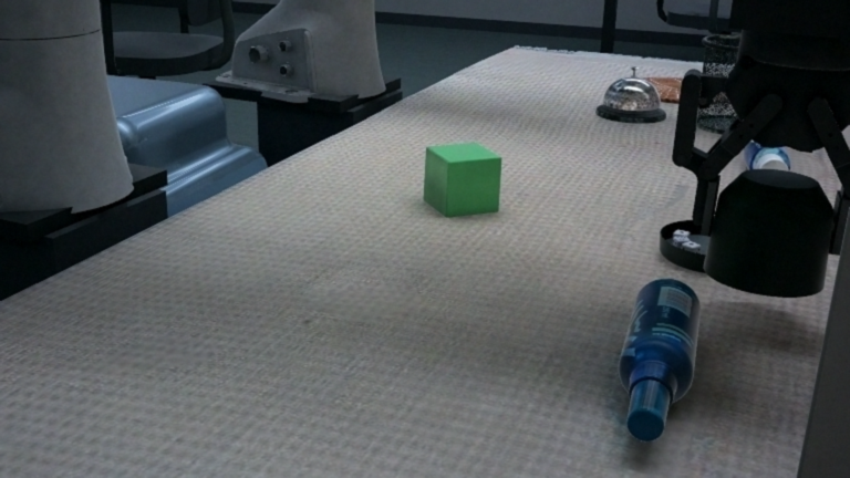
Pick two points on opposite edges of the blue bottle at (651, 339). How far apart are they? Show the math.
Real size ≈ 3.9 cm
Edge pixels: (626, 334), (696, 348)
Size in pixels = √((696 - 626)² + (348 - 334)²) = 71 px
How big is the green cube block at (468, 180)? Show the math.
Real size ≈ 7.0 cm
Edge pixels: (424, 178), (500, 182)
Size in pixels = √((500 - 424)² + (182 - 178)²) = 76 px
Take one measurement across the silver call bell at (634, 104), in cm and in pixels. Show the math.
Real size ≈ 6.7 cm
Edge pixels: (615, 121), (655, 86)
Size in pixels = √((655 - 615)² + (121 - 86)²) = 53 px
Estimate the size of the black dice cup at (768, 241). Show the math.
Real size ≈ 8.4 cm
Edge pixels: (761, 295), (779, 170)
Size in pixels = √((779 - 761)² + (295 - 170)²) = 126 px
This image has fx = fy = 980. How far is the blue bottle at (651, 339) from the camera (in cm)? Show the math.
Depth = focal length · real size / size in pixels = 980 · 3.9 / 71 = 53.8 cm
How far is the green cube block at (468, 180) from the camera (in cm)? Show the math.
Depth = focal length · real size / size in pixels = 980 · 7.0 / 76 = 90.3 cm
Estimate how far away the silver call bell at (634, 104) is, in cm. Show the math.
Depth = focal length · real size / size in pixels = 980 · 6.7 / 53 = 123.9 cm
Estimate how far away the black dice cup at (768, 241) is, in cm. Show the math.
Depth = focal length · real size / size in pixels = 980 · 8.4 / 126 = 65.3 cm
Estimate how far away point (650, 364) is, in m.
0.524
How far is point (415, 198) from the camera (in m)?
0.883
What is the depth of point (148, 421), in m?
0.519
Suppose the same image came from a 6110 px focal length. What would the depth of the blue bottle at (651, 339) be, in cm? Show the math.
Depth = focal length · real size / size in pixels = 6110 · 3.9 / 71 = 335.6 cm
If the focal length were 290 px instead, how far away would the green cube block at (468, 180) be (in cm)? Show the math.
Depth = focal length · real size / size in pixels = 290 · 7.0 / 76 = 26.7 cm
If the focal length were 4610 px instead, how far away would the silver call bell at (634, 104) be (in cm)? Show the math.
Depth = focal length · real size / size in pixels = 4610 · 6.7 / 53 = 582.8 cm
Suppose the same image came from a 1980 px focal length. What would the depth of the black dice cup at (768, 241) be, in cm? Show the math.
Depth = focal length · real size / size in pixels = 1980 · 8.4 / 126 = 132.0 cm
